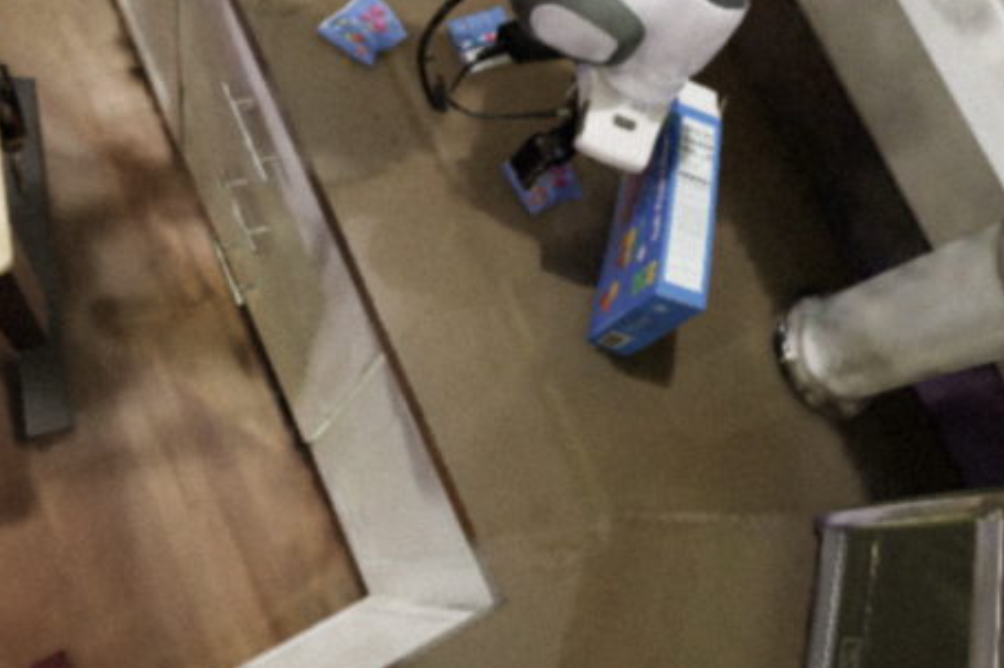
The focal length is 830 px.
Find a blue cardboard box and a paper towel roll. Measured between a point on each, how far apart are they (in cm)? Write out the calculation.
Blue cardboard box: at (669, 294), depth: about 76.2 cm
Paper towel roll: at (976, 316), depth: about 77.2 cm
Gap in the image plane: about 28.8 cm
Depth gap = 77.2 - 76.2 = 1.0 cm
Total distance = sqrt(gap in the image plane^2 + depth gap^2) = sqrt(28.8^2 + 1.0^2) = 28.8 cm
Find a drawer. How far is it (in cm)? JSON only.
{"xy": [303, 393], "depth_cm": 135.4}
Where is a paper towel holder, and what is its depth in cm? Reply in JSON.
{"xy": [855, 406], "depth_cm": 100.6}
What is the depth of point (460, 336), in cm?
84.5
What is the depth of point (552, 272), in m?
0.913
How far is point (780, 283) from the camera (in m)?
1.041
